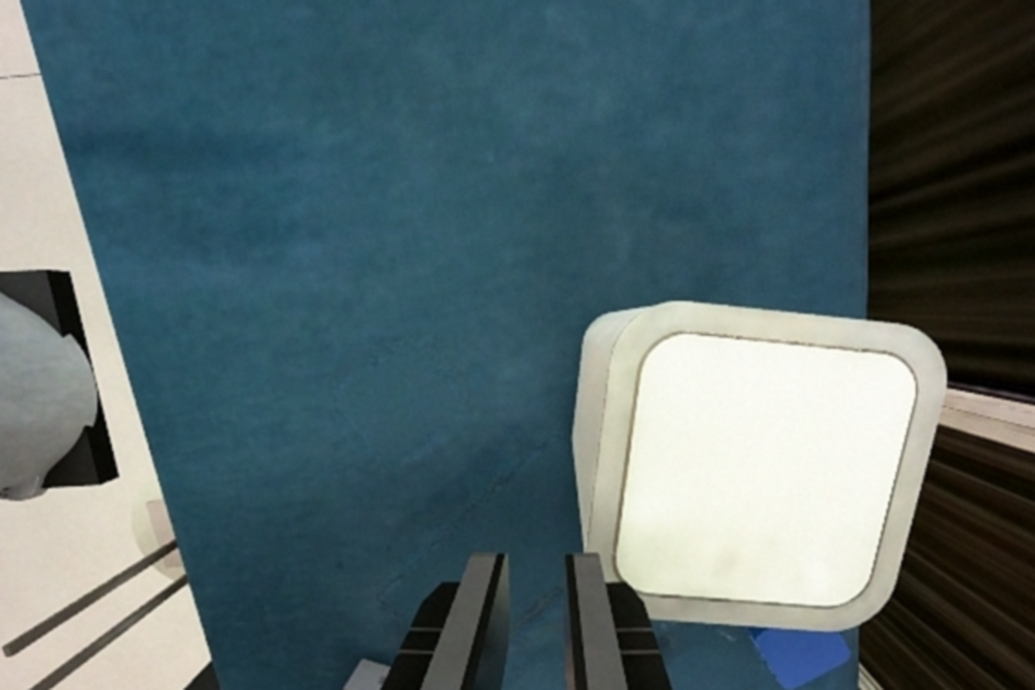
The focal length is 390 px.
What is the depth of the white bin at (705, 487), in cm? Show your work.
Real size ≈ 13.9 cm
Opposite edges: (736, 625), (770, 310)
Apparent size = √((770 - 736)² + (625 - 310)²) = 317 px
Depth = focal length · real size / apparent size = 390 · 13.9 / 317 = 17.1 cm
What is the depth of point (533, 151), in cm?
29.4
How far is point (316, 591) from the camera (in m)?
0.35
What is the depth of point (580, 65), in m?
0.28
